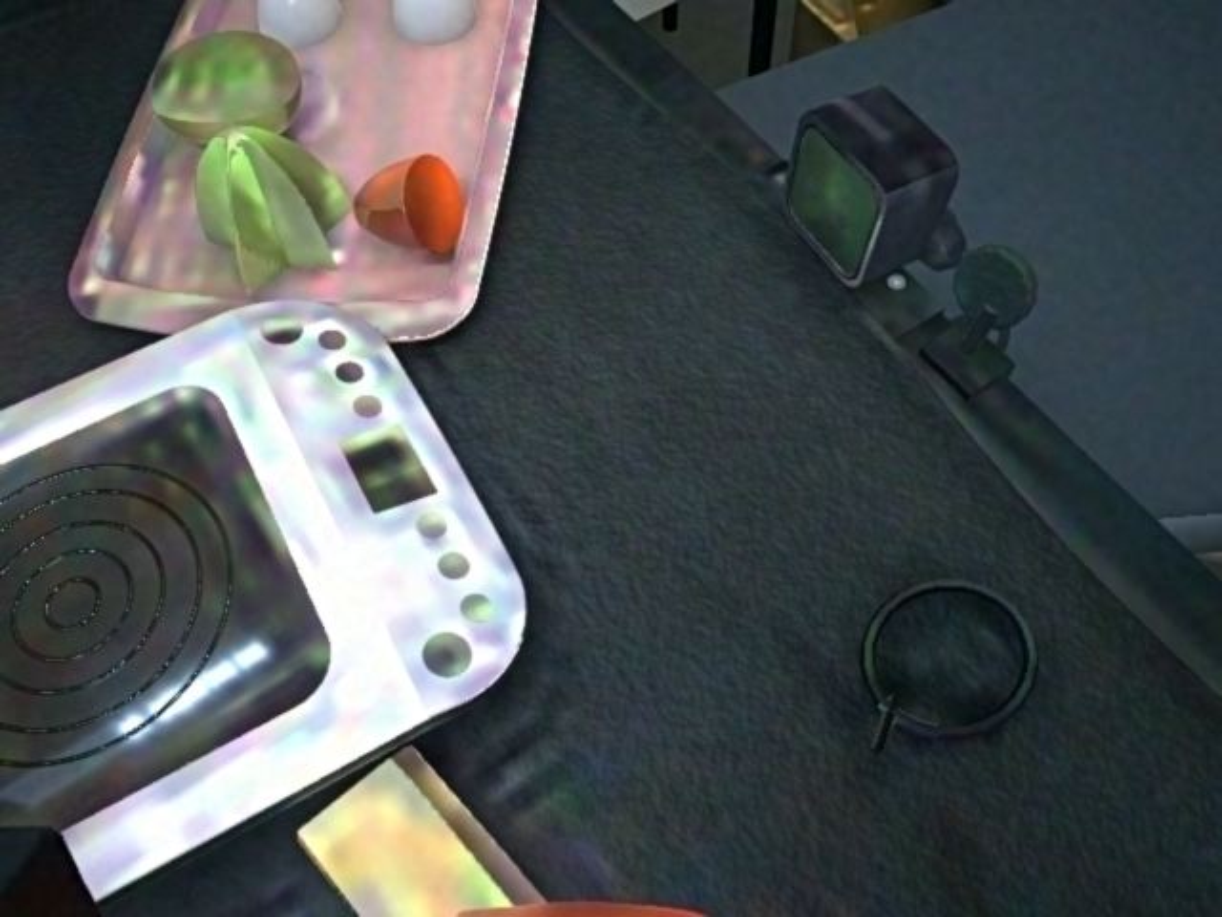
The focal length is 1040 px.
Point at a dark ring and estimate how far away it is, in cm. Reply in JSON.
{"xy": [1001, 602], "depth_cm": 30.7}
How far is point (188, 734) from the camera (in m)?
0.267
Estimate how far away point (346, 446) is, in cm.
31.3
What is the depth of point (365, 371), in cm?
33.2
